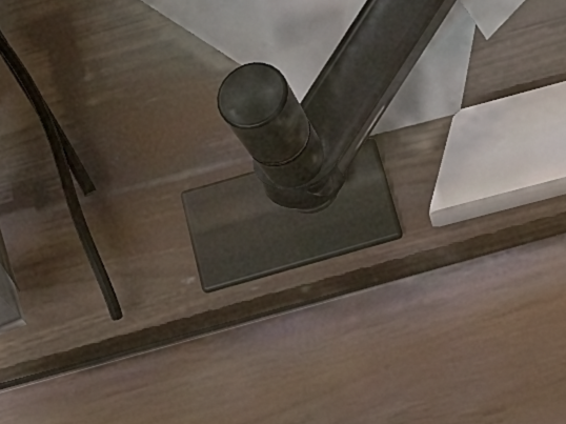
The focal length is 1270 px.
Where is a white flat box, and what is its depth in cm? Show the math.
Position in the image: (543, 149)
Edge pixels: (517, 94), (544, 199)
Size in the image = √((544 − 517)² + (199 − 94)²) = 108 px
True size ≈ 6.7 cm
Depth = focal length × true size / size in the image = 1270 × 6.7 / 108 = 78.8 cm
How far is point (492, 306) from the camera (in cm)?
72.1
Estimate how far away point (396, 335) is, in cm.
72.2
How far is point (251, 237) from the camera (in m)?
0.80
